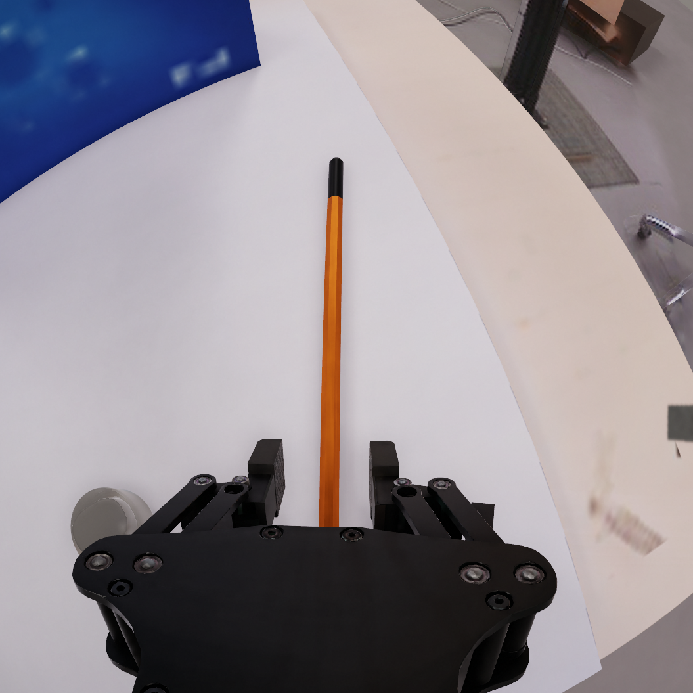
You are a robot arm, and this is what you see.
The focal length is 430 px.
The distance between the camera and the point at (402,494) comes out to 10.7 centimetres.
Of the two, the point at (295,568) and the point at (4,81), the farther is the point at (4,81).
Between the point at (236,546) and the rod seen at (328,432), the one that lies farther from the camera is the rod seen at (328,432).
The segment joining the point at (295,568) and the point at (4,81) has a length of 26.6 centimetres.
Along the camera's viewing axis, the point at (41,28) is 14.0 centimetres out.
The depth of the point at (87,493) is 13.7 centimetres.
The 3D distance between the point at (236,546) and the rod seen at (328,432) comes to 7.9 centimetres.
